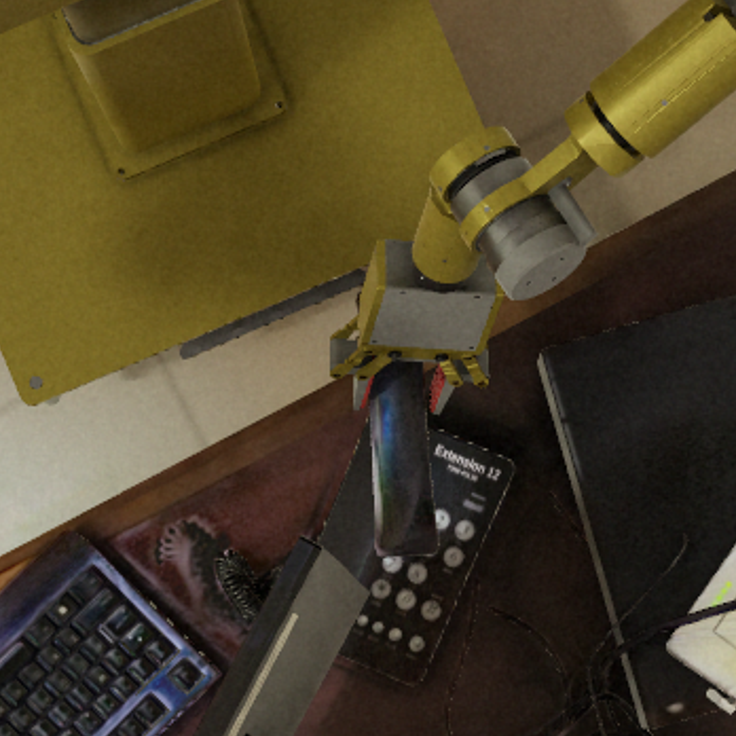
- How far is the black monitor at (x=316, y=618) from where the picture was taken in meters?
- 2.66 meters
- Looking at this photo, what's the depth of the black keyboard at (x=45, y=686) in meters?
- 2.94 meters
- Compute the depth of the point at (x=402, y=671) in camera coordinates. (Unit: meters)
- 2.94 meters
- What's the distance from my viewpoint to the black handset at (x=396, y=383) in meters?
- 2.79 meters
- Say how far the black handset at (x=396, y=383) is from the black monitor at (x=316, y=618). (Unit: meters)
- 0.22 meters
- distance from camera to the point at (x=381, y=280) in meters?
- 2.61 meters
- What's the depth to the point at (x=252, y=493) in meters?
- 2.98 meters
